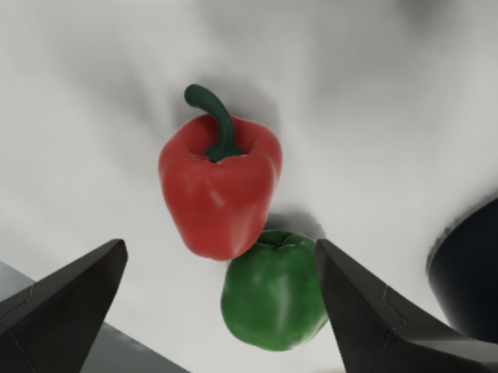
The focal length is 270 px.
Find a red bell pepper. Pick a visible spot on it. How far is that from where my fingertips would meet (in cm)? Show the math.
Where the fingertips would meet: at (220, 249), depth ≈ 11.6 cm
Red bell pepper: at (226, 179), depth ≈ 11.0 cm
Forward = object depth - fingertip depth = 11.0 - 11.6 = -0.6 cm
Right of the fingertips ≈ 0.3 cm
Down from the fingertips ≈ -2.9 cm
Straight-line distance = sqrt(forward^2 + right^2 + down^2) = sqrt((-0.6)^2 + 0.3^2 + (-2.9)^2) = 3.0 cm
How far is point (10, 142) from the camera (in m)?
0.17
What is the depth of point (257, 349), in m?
0.33
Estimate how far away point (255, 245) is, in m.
0.18
